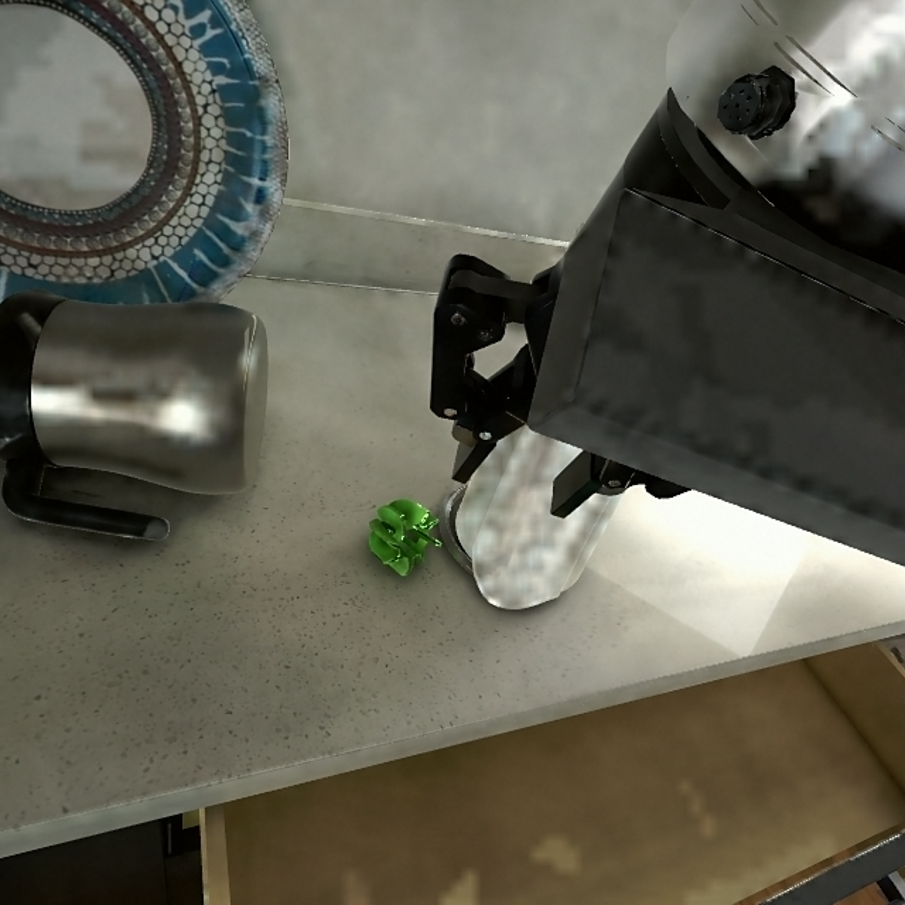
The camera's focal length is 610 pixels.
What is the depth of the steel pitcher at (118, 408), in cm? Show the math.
Physical size ~ 17.0 cm
Opposite edges: (109, 534), (127, 305)
Size in pixels = sqrt((127 - 109)**2 + (534 - 305)**2) = 230 px
Depth = focal length * physical size / size in pixels = 610 * 17.0 / 230 = 45.1 cm
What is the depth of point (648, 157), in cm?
15.0
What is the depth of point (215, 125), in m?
0.625
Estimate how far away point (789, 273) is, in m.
0.101
